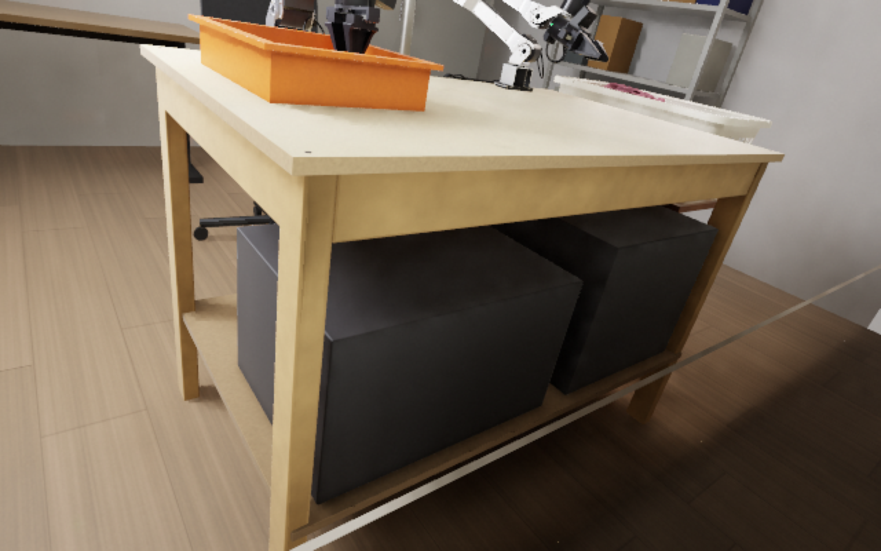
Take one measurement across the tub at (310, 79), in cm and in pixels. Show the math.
Actual size ≈ 39.4 cm
Edge pixels: (201, 54), (427, 87)
Apparent size = sqrt((427 - 201)^2 + (87 - 54)^2) = 228 px
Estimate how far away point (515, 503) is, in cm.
121.9
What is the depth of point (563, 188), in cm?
79.2
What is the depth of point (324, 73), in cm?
72.0
